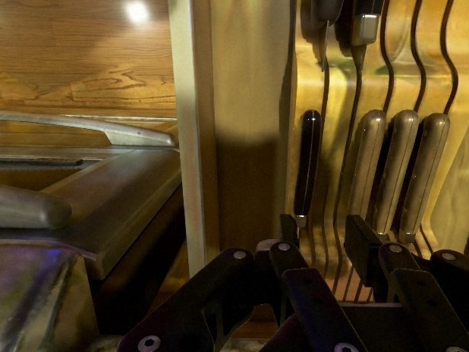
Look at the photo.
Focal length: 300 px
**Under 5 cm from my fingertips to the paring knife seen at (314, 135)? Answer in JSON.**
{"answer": false}

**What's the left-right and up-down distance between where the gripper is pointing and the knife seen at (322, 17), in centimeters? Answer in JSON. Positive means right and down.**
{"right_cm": 0.8, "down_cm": -12.1}

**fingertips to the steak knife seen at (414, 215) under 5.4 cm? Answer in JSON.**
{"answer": false}

